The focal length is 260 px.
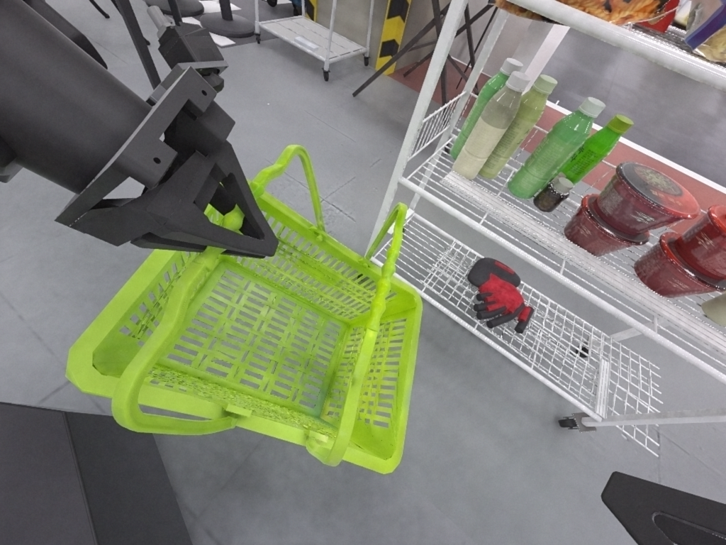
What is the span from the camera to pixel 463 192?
1.652 feet

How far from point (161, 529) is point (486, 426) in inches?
26.18

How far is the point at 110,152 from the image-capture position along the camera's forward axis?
0.110 m

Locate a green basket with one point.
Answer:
(119, 366)

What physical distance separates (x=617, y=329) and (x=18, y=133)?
131.7 cm

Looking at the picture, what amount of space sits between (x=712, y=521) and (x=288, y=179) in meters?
1.074

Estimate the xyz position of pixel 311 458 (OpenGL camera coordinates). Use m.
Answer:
(-0.110, -0.395, -0.547)

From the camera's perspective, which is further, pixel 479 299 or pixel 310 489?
pixel 479 299

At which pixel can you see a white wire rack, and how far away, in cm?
[424,101], 38.6 cm

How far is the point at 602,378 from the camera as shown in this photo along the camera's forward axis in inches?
24.92

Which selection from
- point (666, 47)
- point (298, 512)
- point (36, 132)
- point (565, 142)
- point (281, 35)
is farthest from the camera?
point (281, 35)

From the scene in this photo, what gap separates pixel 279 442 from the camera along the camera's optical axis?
1.808 feet

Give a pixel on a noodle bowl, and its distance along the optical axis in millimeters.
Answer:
[666, 269], 433 millimeters

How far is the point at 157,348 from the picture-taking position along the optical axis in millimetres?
136

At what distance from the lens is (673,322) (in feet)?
1.391

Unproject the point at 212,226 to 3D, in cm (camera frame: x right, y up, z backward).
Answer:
(-8.5, 2.6, -14.6)

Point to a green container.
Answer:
(572, 139)

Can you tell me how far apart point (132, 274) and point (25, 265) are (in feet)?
0.781

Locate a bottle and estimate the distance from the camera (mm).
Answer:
(469, 168), 512 mm

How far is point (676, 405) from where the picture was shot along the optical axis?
0.781 meters

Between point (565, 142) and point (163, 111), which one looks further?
point (565, 142)

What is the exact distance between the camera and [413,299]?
0.439m

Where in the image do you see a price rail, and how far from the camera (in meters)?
(662,308), 0.434 meters
